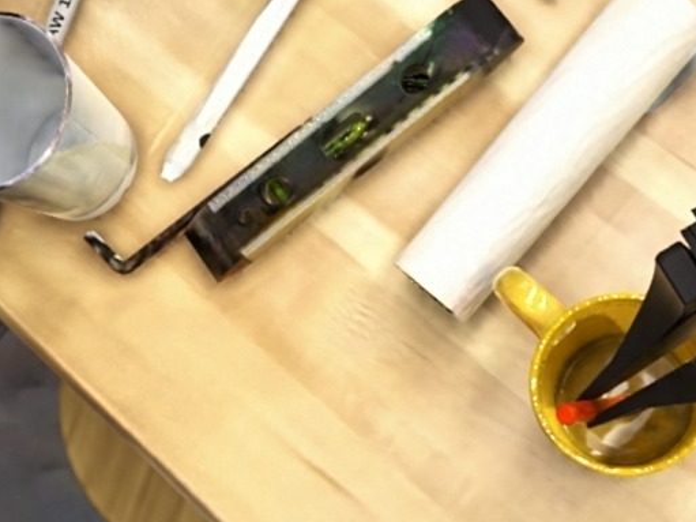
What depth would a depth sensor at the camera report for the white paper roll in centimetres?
The depth at the white paper roll is 59.4 centimetres.
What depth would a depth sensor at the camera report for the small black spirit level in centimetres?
The depth at the small black spirit level is 65.2 centimetres.
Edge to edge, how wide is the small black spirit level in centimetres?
In reality, the small black spirit level is 4.5 centimetres wide.
